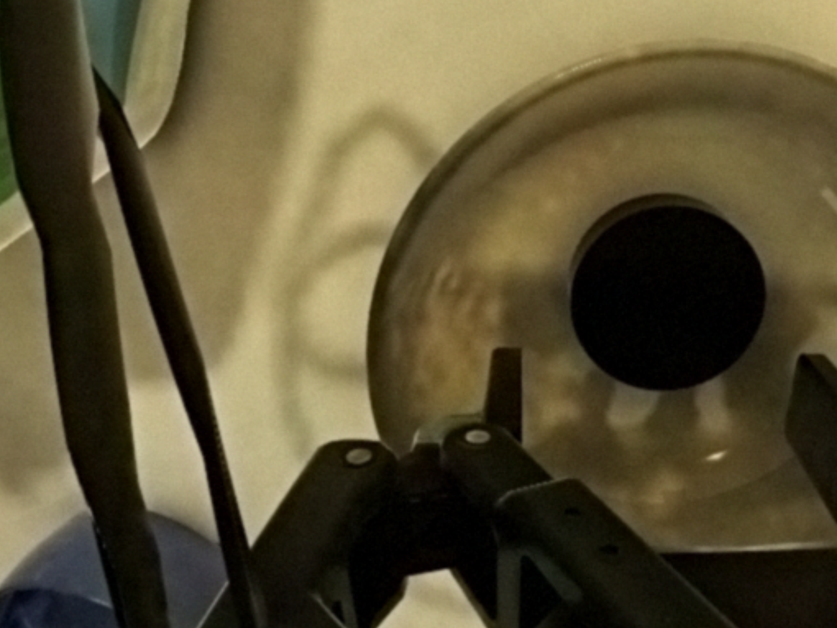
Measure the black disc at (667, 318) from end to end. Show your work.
Actual size ≈ 5.1 cm
Edges: (667, 193), (667, 391)
Size in pixels = 391 − 193 = 198 px
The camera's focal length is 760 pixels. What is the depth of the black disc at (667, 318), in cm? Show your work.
Depth = focal length × actual size ÷ size in pixels = 760 × 5.1 ÷ 198 = 19.6 cm
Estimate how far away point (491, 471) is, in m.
0.111
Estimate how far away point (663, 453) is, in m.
0.213
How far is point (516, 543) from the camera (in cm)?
9.8
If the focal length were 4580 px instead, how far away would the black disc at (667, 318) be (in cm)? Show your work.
Depth = focal length × actual size ÷ size in pixels = 4580 × 5.1 ÷ 198 = 118.0 cm
